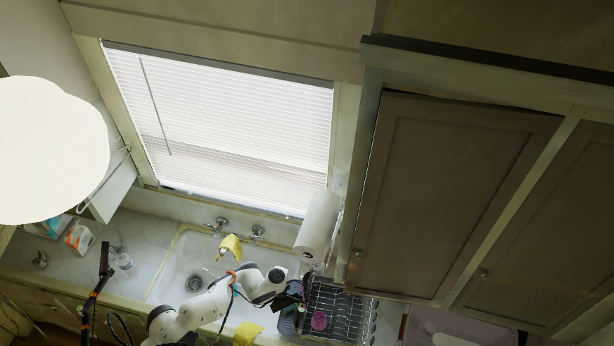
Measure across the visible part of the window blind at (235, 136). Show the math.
Real size ≈ 87.6 cm
Opposite edges: (130, 117), (328, 153)
Size in the image = sqrt((328 - 130)^2 + (153 - 117)^2) = 201 px
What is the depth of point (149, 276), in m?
2.367
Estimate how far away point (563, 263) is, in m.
1.436
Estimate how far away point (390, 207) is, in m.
1.397
